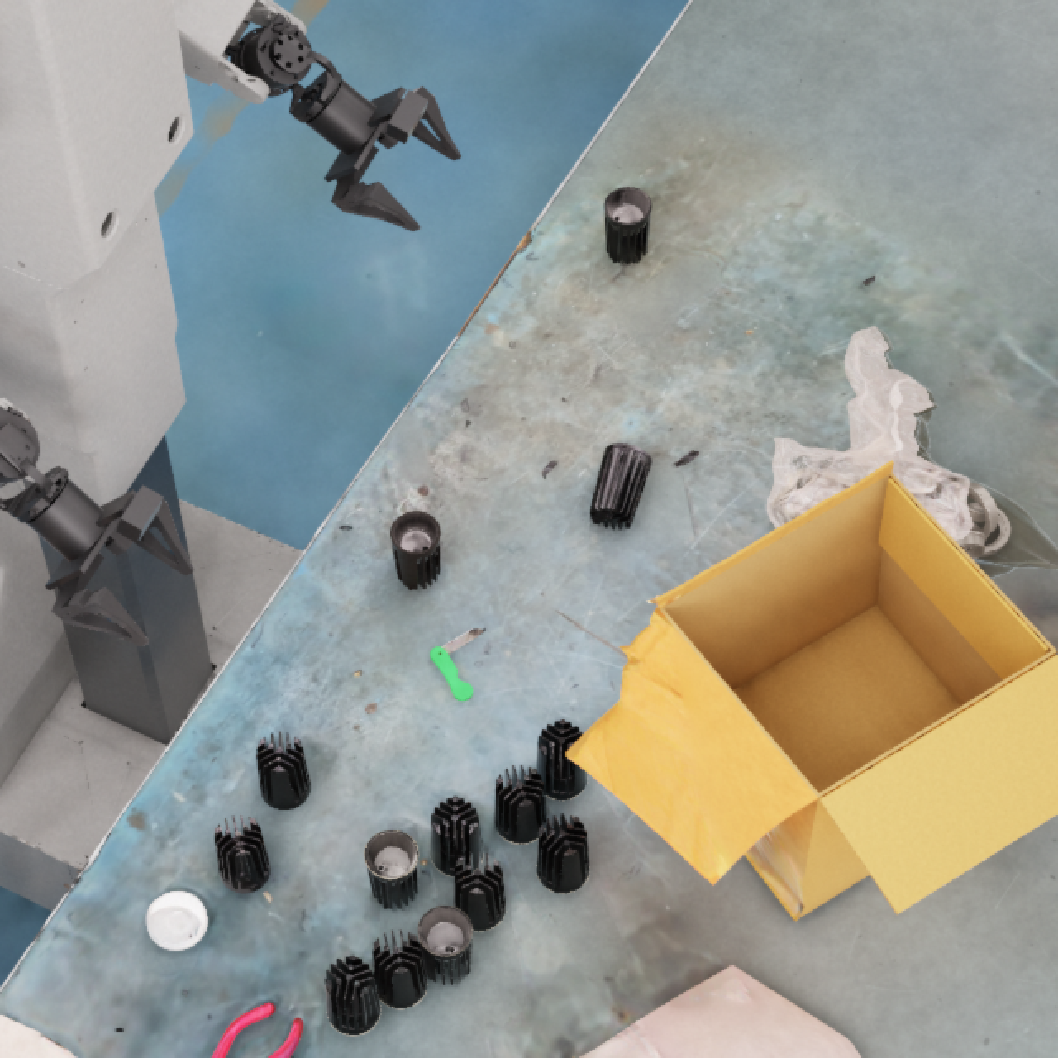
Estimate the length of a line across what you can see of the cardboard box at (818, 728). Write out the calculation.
True size ≈ 37.2 cm
Opposite edges: (655, 831), (1014, 606)
Apparent size = √((1014 - 655)² + (831 - 606)²) = 424 px
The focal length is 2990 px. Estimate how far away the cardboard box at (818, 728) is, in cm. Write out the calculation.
Depth = focal length · true size / apparent size = 2990 · 37.2 / 424 = 262.3 cm
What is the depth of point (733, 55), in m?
3.283
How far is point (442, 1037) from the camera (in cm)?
270.9
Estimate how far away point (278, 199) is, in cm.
432.1
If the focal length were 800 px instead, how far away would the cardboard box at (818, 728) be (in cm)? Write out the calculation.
Depth = focal length · true size / apparent size = 800 · 37.2 / 424 = 70.2 cm
